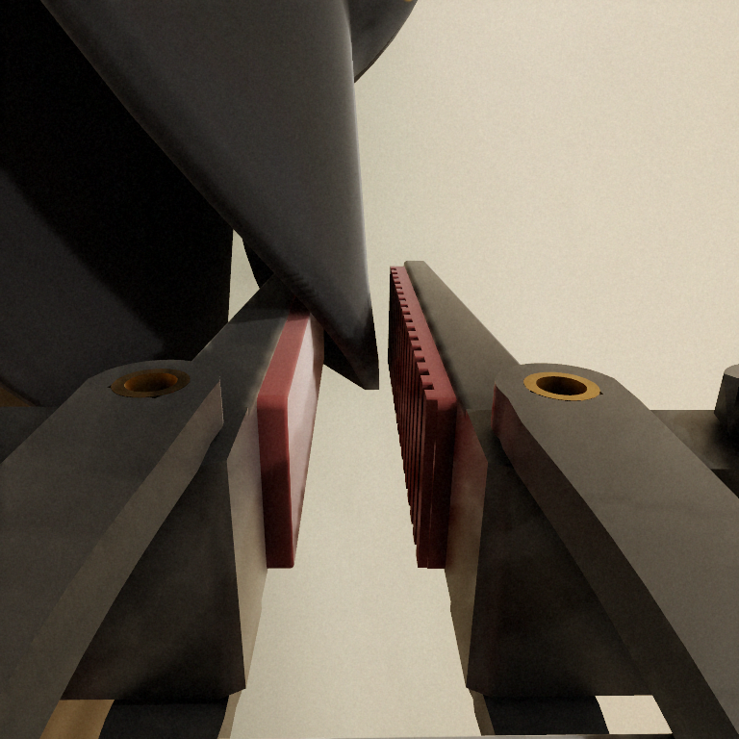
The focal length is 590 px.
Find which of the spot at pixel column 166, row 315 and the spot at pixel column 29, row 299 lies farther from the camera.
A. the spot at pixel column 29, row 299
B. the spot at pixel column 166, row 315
B
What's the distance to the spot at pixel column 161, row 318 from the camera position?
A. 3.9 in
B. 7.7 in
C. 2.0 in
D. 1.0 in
A
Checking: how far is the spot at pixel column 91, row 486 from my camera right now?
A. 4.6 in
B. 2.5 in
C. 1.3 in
C
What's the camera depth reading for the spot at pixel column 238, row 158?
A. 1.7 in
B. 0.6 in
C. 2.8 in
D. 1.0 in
C
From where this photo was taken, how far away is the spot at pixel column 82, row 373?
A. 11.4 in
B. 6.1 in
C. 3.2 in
C
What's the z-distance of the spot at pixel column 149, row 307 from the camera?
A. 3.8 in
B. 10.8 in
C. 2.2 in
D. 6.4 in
A
